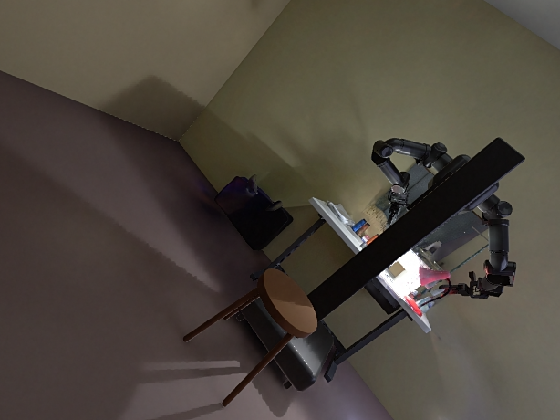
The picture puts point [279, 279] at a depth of 1.27 m.
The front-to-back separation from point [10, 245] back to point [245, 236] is 1.43 m.
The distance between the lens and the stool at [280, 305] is 1.10 m.
